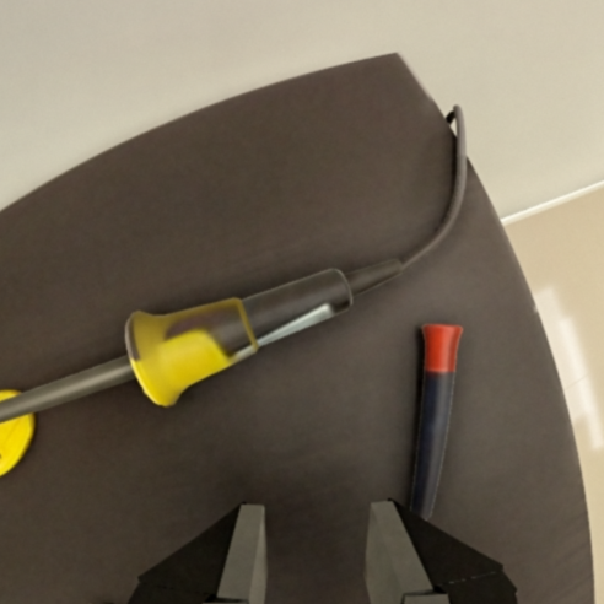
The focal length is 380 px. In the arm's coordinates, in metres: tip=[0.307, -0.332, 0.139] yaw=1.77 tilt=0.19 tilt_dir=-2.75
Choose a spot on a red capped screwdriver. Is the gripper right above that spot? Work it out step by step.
Red capped screwdriver: pixel (447, 336)
Spot straight below the gripper: (315, 487)
Error right in the picture: about 0.050 m
Error up in the picture: about 0.059 m
Picture right, in the arm's axes = (cos(yaw), sin(yaw)) = (cos(1.77), sin(1.77)) = (-0.198, 0.980)
Picture up, in the arm's axes = (-sin(yaw), cos(yaw)) = (-0.980, -0.198)
Move = error right * picture right + error up * picture up = 0.050 * (-0.198, 0.980) + 0.059 * (-0.980, -0.198) = (-0.068, 0.037) m
Goal = tip + move = (0.307, -0.332) + (-0.068, 0.037) = (0.239, -0.295) m
Length of the move = sqrt((-0.068)^2 + 0.037^2) = 0.077 m
Lined up (within 0.02 m)? 0.077 >= 0.02, so no
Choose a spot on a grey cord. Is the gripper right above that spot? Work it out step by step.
Grey cord: pixel (445, 228)
Spot straight below the gripper: (315, 487)
Error right in the picture: about 0.056 m
Error up in the picture: about 0.105 m
Picture right, in the arm's axes = (cos(yaw), sin(yaw)) = (cos(1.77), sin(1.77)) = (-0.198, 0.980)
Picture up, in the arm's axes = (-sin(yaw), cos(yaw)) = (-0.980, -0.198)
Move = error right * picture right + error up * picture up = 0.056 * (-0.198, 0.980) + 0.105 * (-0.980, -0.198) = (-0.114, 0.034) m
Goal = tip + move = (0.307, -0.332) + (-0.114, 0.034) = (0.193, -0.298) m
Length of the move = sqrt((-0.114)^2 + 0.034^2) = 0.119 m
Lined up (within 0.02 m)? 0.119 >= 0.02, so no
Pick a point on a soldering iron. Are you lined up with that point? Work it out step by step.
Soldering iron: pixel (174, 365)
Spot straight below the gripper: (315, 487)
Error right in the picture: about -0.047 m
Error up in the picture: about 0.050 m
Picture right, in the arm's axes = (cos(yaw), sin(yaw)) = (cos(1.77), sin(1.77)) = (-0.198, 0.980)
Picture up, in the arm's axes = (-sin(yaw), cos(yaw)) = (-0.980, -0.198)
Move = error right * picture right + error up * picture up = -0.047 * (-0.198, 0.980) + 0.050 * (-0.980, -0.198) = (-0.040, -0.056) m
Goal = tip + move = (0.307, -0.332) + (-0.040, -0.056) = (0.267, -0.388) m
Length of the move = sqrt((-0.040)^2 + (-0.056)^2) = 0.069 m
Lined up (within 0.02 m)? 0.069 >= 0.02, so no
